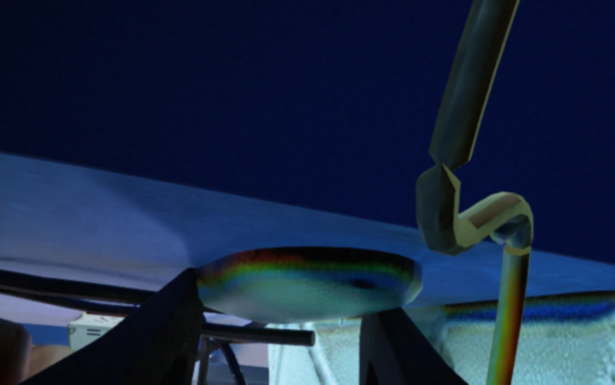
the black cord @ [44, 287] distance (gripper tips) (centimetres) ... 5.3
